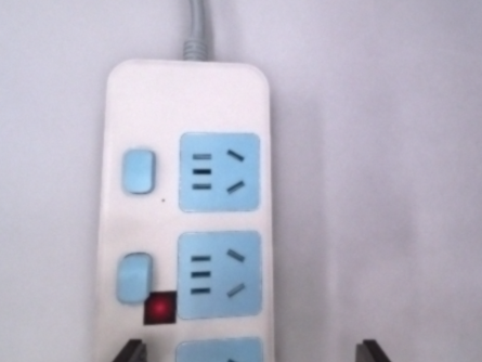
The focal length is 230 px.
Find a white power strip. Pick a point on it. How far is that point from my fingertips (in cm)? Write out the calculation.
Where the fingertips would meet: at (252, 337), depth ≈ 9.9 cm
White power strip: at (202, 164), depth ≈ 9.8 cm
Ahead = object depth - fingertip depth = 9.8 - 9.9 = -0.1 cm
Right of the fingertips ≈ -2.1 cm
Down from the fingertips ≈ -7.4 cm
Straight-line distance = sqrt(ahead^2 + right^2 + down^2) = sqrt((-0.1)^2 + (-2.1)^2 + (-7.4)^2) = 7.7 cm
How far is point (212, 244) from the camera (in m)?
0.095
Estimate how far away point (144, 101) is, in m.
0.099
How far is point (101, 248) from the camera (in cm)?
9.2
